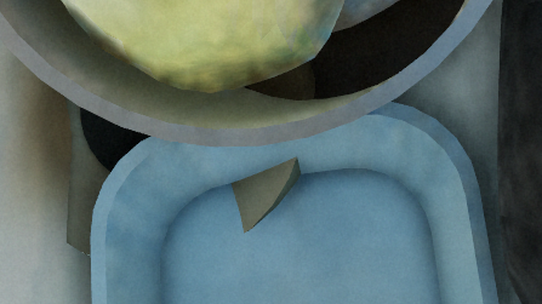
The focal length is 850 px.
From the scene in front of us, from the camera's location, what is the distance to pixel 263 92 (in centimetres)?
19.1

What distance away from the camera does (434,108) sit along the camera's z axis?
0.190 m

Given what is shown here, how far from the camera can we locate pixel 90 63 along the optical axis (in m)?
0.135

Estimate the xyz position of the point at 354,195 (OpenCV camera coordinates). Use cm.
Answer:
(1.9, 1.0, 18.7)

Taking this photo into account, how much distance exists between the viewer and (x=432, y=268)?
0.590ft

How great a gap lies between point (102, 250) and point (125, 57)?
6.0cm

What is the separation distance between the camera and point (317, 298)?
0.182 m

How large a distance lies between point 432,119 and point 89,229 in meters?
0.082

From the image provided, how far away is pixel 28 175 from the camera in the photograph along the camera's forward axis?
196 mm

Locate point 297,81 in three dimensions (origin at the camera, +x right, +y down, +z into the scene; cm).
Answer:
(0.6, -1.5, 18.7)

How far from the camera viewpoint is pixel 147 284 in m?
0.184

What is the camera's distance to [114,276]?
17.7cm

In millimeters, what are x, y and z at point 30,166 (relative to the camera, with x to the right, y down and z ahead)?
(-54, 3, 196)

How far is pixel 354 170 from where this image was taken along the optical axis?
0.619 feet
